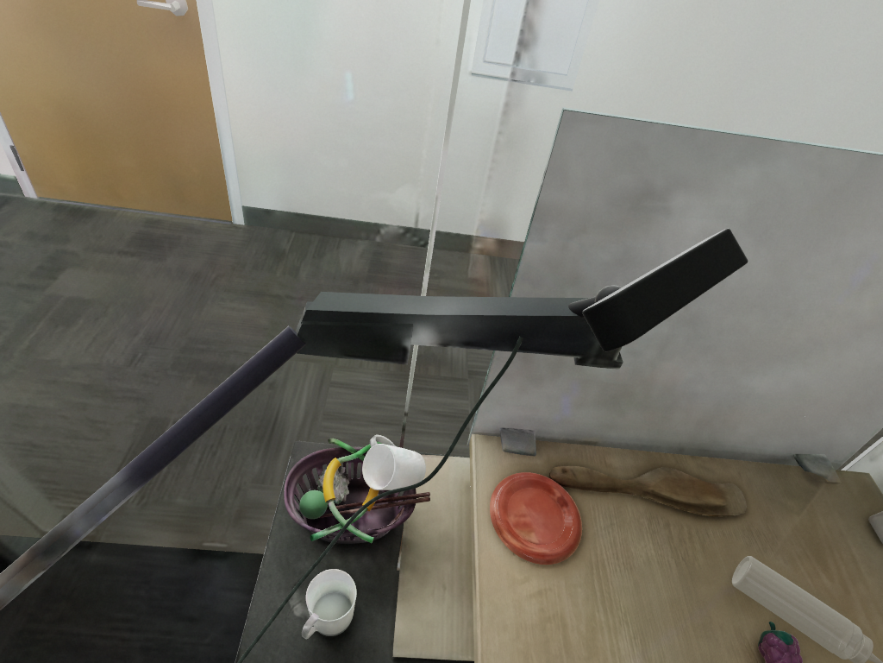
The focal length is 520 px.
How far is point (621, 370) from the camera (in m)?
0.815
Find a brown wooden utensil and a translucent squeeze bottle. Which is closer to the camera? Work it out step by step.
Brown wooden utensil: pixel (690, 495), depth ~ 85.2 cm
Translucent squeeze bottle: pixel (813, 623), depth ~ 69.8 cm
Compare the depths: 69.8 < 85.2
Closer to the camera: translucent squeeze bottle
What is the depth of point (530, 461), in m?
0.871
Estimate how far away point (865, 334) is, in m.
0.775
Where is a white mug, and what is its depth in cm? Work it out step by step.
Position in the image: (331, 607)
Opposite edges: (326, 636), (334, 568)
Apparent size = sqrt((334 - 326)**2 + (636 - 568)**2) = 68 px
Real size ~ 9.9 cm
Distance from the camera = focal length * real size / apparent size = 520 * 9.9 / 68 = 75.7 cm
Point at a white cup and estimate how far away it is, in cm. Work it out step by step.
Position in the image: (385, 464)
Opposite edges: (381, 490), (402, 448)
Apparent size = sqrt((402 - 381)**2 + (490 - 448)**2) = 47 px
Real size ~ 7.6 cm
Distance from the camera = focal length * real size / apparent size = 520 * 7.6 / 47 = 84.1 cm
